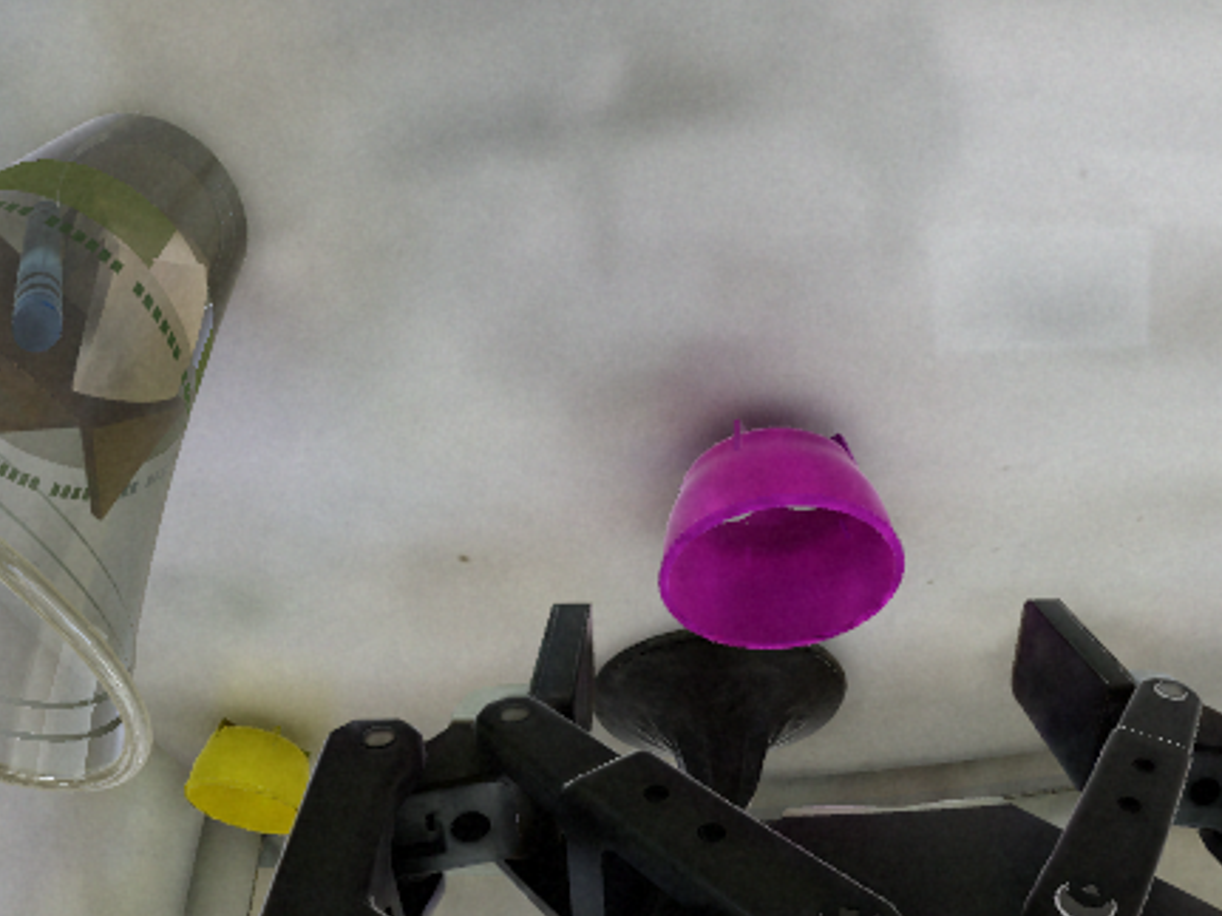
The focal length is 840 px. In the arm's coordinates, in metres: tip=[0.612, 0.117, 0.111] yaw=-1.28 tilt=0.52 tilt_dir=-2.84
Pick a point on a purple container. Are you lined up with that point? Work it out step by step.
Purple container: pixel (744, 579)
Where the gripper would land: (777, 434)
Offset right in the image ≈ -0.006 m
Offset up in the image ≈ -0.043 m
Image right, in the arm's axes = (cos(yaw), sin(yaw)) = (cos(-1.28), sin(-1.28)) = (0.287, -0.958)
Image up, in the arm's axes = (-sin(yaw), cos(yaw)) = (0.958, 0.287)
Move = offset right × image right + offset up × image up = -0.006 × (0.287, -0.958) + (-0.043) × (0.958, 0.287) = (-0.043, -0.007) m
New position = tip + move = (0.612, 0.117) + (-0.043, -0.007) = (0.569, 0.110) m
Length of the move = √((-0.043)² + (-0.007)²) = 0.044 m
Lined up (within 0.02 m)? 0.044 ≥ 0.02, so no
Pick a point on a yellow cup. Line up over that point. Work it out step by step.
Yellow cup: pixel (273, 767)
Where the gripper would land: (777, 434)
Offset right in the image ≈ -0.191 m
Offset up in the image ≈ -0.163 m
Image right, in the arm's axes = (cos(yaw), sin(yaw)) = (cos(-1.28), sin(-1.28)) = (0.287, -0.958)
Image up, in the arm's axes = (-sin(yaw), cos(yaw)) = (0.958, 0.287)
Move = offset right × image right + offset up × image up = -0.191 × (0.287, -0.958) + (-0.163) × (0.958, 0.287) = (-0.211, 0.136) m
New position = tip + move = (0.612, 0.117) + (-0.211, 0.136) = (0.401, 0.253) m
Length of the move = √((-0.211)² + 0.136²) = 0.251 m
Already lined up (within 0.02 m)? 0.251 ≥ 0.02, so no
